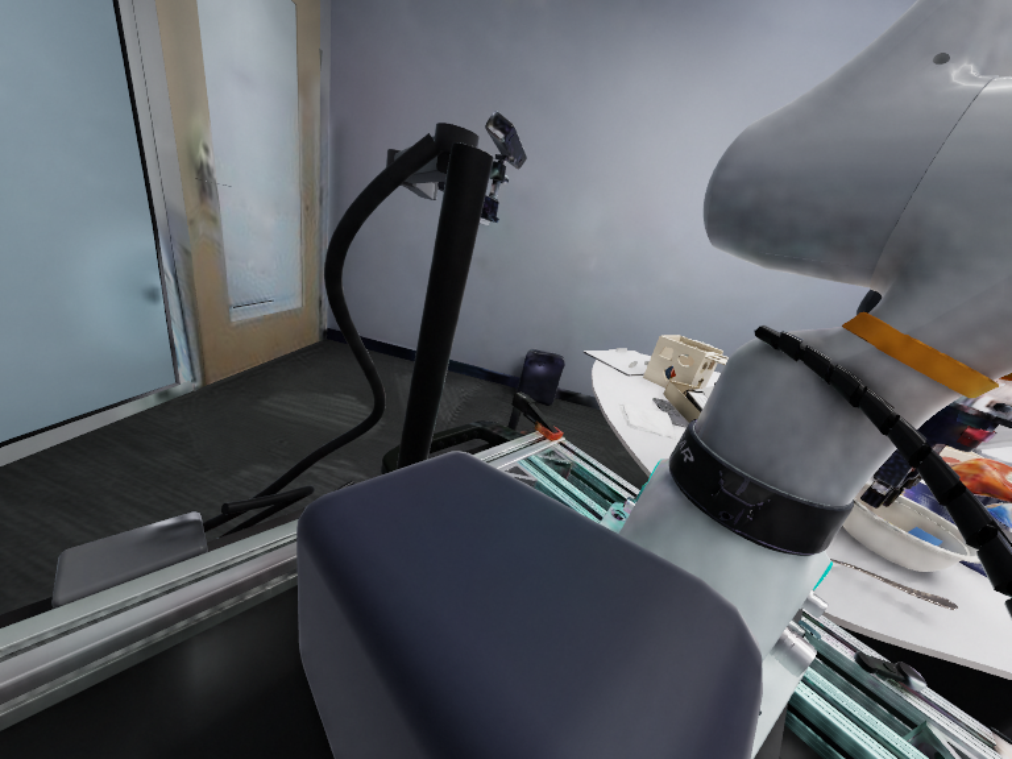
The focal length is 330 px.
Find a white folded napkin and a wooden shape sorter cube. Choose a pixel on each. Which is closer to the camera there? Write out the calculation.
White folded napkin: pixel (643, 422), depth ≈ 73.6 cm
Wooden shape sorter cube: pixel (675, 345), depth ≈ 97.6 cm
Comparison: 73.6 < 97.6
Closer to the camera: white folded napkin
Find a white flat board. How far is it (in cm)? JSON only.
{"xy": [604, 357], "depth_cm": 115.4}
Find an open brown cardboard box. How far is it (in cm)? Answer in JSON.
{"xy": [670, 392], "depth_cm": 91.7}
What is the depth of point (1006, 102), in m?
0.155
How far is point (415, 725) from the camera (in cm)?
9.1
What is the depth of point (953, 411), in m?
0.455
